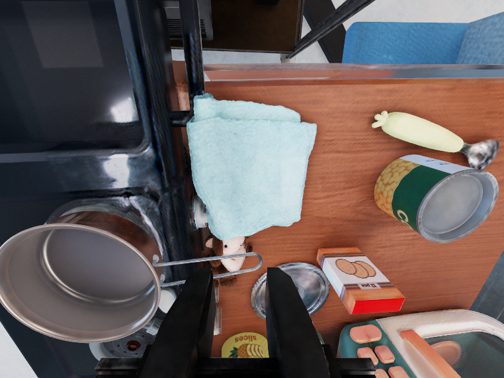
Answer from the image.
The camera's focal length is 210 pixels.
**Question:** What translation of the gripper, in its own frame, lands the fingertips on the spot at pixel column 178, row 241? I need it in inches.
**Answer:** Measured from the fingertips in the tool frame, the spot at pixel column 178, row 241 lies 2.0 inches to the left, 0.5 inches down and 2.3 inches forward.

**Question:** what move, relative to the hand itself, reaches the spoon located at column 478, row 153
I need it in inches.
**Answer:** 9.0 inches to the right, 1.8 inches up and 4.5 inches forward to get there.

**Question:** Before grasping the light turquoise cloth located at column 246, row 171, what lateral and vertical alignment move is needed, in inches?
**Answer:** Needs 0.2 inches to the right and 1.5 inches up to point at the light turquoise cloth.

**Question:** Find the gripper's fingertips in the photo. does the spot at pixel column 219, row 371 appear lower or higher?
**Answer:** In the photo, the spot at pixel column 219, row 371 appears lower than the gripper's fingertips.

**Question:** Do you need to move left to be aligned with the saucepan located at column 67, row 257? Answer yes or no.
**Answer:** yes

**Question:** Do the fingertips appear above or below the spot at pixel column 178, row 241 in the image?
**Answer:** In the image, the fingertips are below the spot at pixel column 178, row 241.

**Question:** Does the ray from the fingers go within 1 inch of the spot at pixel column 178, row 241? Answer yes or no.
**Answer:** no

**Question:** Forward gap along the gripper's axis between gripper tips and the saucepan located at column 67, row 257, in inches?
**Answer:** Something like 1.6 inches.

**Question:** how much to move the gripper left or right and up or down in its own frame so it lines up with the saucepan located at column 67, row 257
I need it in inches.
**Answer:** Aligning the claw with the saucepan located at column 67, row 257 in the tool frame takes 5.1 inches to the left and 0.6 inches down.

